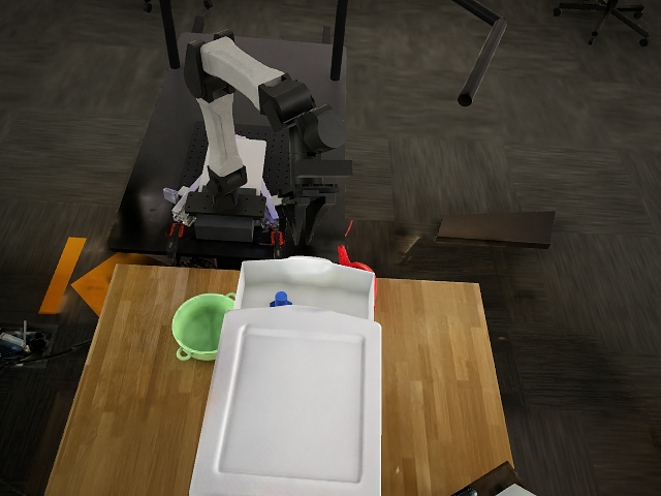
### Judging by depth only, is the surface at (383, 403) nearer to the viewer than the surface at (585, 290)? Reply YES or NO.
YES

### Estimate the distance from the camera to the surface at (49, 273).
2.19 meters

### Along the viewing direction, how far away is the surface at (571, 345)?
2.17 meters

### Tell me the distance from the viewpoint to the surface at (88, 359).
1.21 meters

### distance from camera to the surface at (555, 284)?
2.35 meters

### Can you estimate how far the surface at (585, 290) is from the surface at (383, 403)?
1.50 meters

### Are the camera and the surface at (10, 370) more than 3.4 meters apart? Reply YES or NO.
NO

